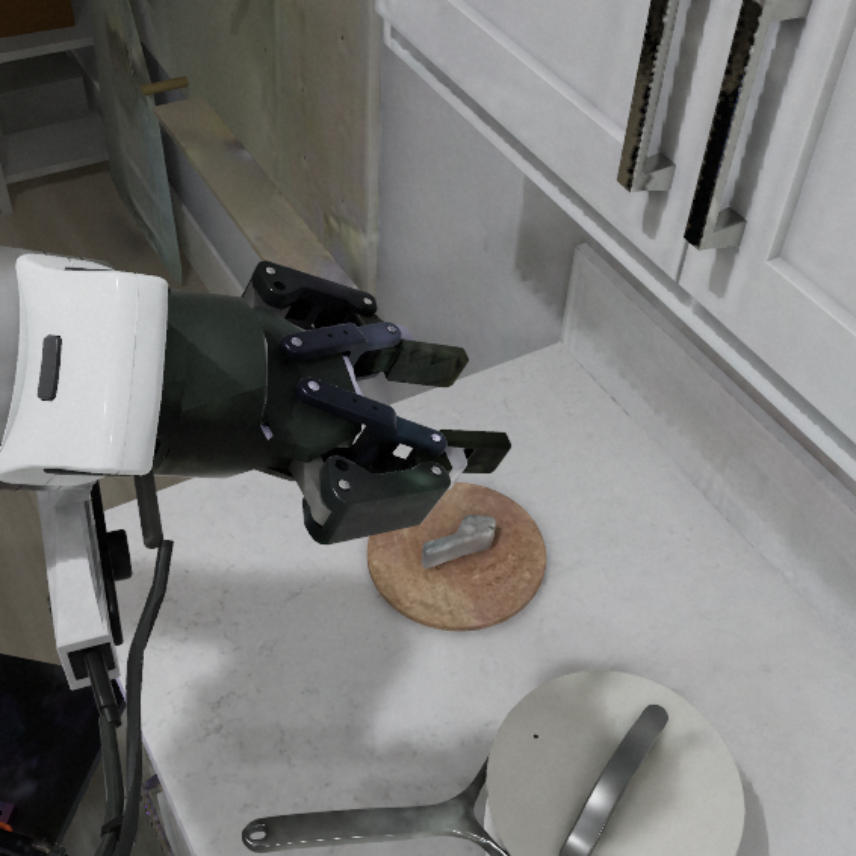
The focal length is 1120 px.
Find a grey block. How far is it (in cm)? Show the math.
Position in the image: (478, 539)
Edge pixels: (422, 549), (494, 526)
Size in the image = sqrt((494 - 422)**2 + (549 - 526)**2) = 76 px
Actual size ~ 7.9 cm
Distance = focal length * actual size / size in the image = 1120 * 7.9 / 76 = 116.4 cm
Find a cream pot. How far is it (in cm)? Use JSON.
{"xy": [339, 826], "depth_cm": 83.0}
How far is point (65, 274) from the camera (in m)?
0.36
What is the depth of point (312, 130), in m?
1.91
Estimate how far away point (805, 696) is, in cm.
107.7
